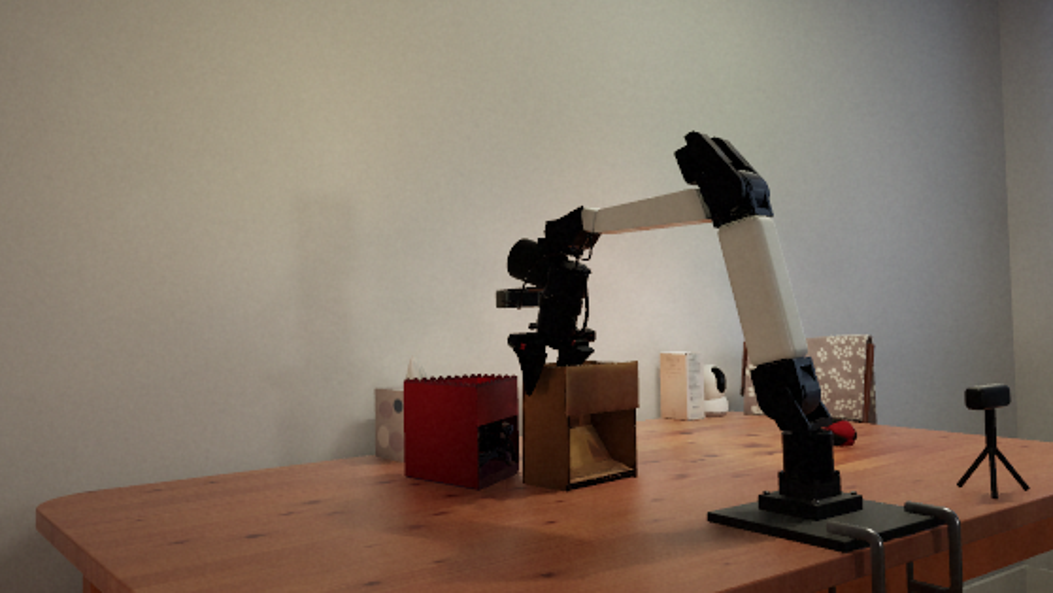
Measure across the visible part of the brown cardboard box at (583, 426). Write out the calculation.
True size: about 17.8 cm
Opposite edges: (522, 426), (635, 426)
Apparent size = 635 - 522 = 113 px
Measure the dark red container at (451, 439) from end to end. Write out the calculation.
True size: about 18.1 cm
Opposite edges: (404, 432), (518, 432)
Apparent size = 518 - 404 = 114 px
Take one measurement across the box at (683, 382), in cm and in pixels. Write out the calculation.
True size: about 15.5 cm
Opposite edges: (683, 351), (683, 421)
Apparent size = 421 - 351 = 70 px
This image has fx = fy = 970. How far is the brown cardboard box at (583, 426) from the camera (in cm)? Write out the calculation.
Depth = focal length * true size / apparent size = 970 * 17.8 / 113 = 152.8 cm
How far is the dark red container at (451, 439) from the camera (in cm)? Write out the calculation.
Depth = focal length * true size / apparent size = 970 * 18.1 / 114 = 154.0 cm
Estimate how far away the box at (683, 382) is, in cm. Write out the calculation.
Depth = focal length * true size / apparent size = 970 * 15.5 / 70 = 214.8 cm
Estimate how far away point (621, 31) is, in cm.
223.3
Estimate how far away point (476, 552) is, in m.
1.07
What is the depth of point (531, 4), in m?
2.08
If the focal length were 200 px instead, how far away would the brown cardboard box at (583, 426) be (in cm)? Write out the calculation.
Depth = focal length * true size / apparent size = 200 * 17.8 / 113 = 31.5 cm
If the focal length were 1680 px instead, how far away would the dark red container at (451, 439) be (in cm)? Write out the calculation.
Depth = focal length * true size / apparent size = 1680 * 18.1 / 114 = 266.7 cm
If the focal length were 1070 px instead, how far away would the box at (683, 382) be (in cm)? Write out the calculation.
Depth = focal length * true size / apparent size = 1070 * 15.5 / 70 = 236.9 cm
